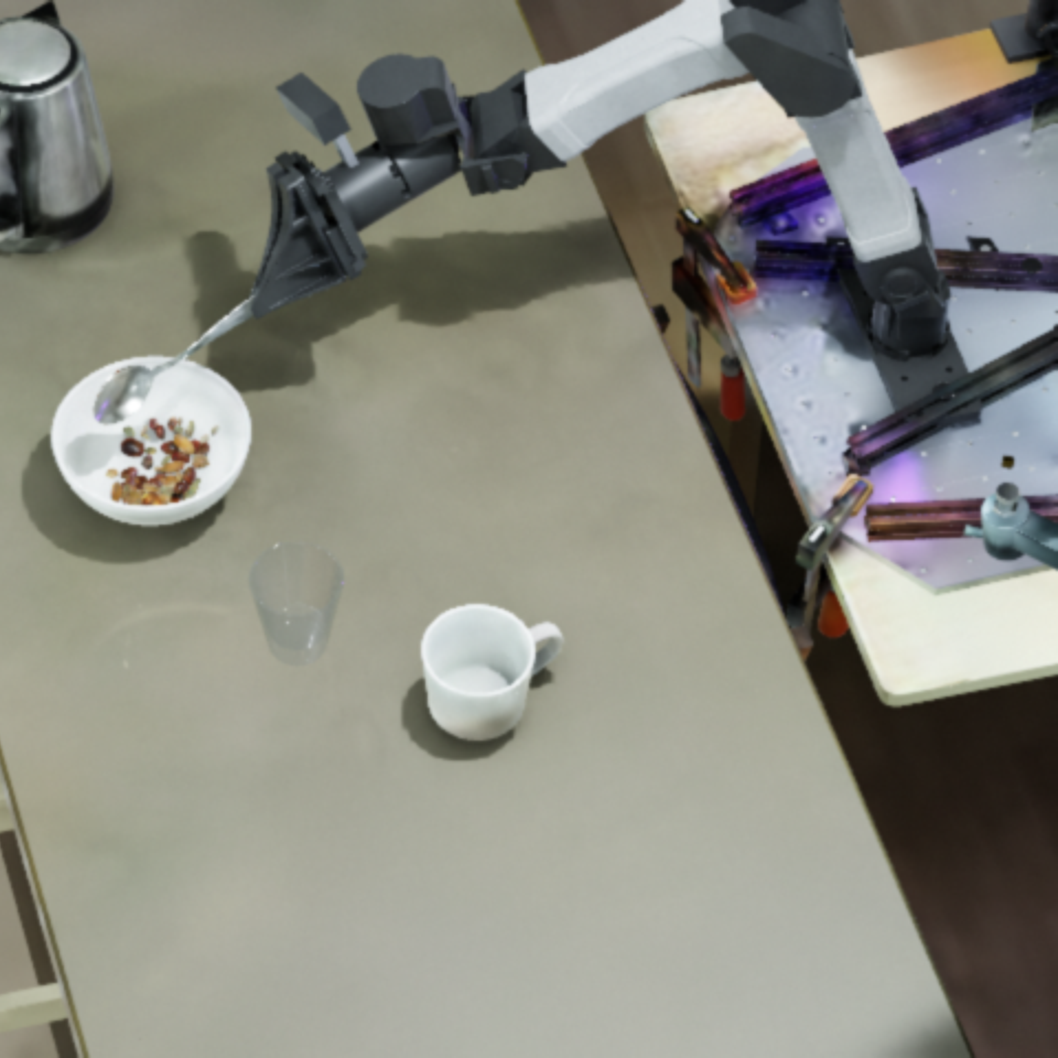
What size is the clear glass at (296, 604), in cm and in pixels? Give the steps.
Physical size ≈ 10.0 cm
Endpoints: (296, 542), (296, 665)
Size in the image = 665 − 542 = 123 px
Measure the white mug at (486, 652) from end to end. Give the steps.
Physical size ≈ 10.5 cm
Endpoints: (442, 726), (510, 612)
Size in the image = √((510 − 442)² + (726 − 612)²) = 133 px
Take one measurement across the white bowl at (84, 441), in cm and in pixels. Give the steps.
Physical size ≈ 16.3 cm
Endpoints: (51, 440), (250, 440)
Size in the image = 250 − 51 = 199 px
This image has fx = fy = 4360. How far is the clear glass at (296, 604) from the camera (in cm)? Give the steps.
Distance from the camera = focal length × physical size / size in the image = 4360 × 10.0 / 123 = 354.5 cm
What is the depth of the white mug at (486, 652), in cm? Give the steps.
Distance from the camera = focal length × physical size / size in the image = 4360 × 10.5 / 133 = 344.2 cm
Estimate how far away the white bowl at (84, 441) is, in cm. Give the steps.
Distance from the camera = focal length × physical size / size in the image = 4360 × 16.3 / 199 = 357.1 cm
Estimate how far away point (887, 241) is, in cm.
361.2
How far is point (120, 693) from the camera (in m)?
3.50
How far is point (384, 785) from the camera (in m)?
3.43
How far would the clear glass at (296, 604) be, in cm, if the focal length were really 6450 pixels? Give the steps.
Distance from the camera = focal length × physical size / size in the image = 6450 × 10.0 / 123 = 524.4 cm
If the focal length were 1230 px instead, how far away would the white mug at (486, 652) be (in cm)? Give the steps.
Distance from the camera = focal length × physical size / size in the image = 1230 × 10.5 / 133 = 97.1 cm
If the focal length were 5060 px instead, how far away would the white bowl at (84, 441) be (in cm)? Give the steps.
Distance from the camera = focal length × physical size / size in the image = 5060 × 16.3 / 199 = 414.5 cm
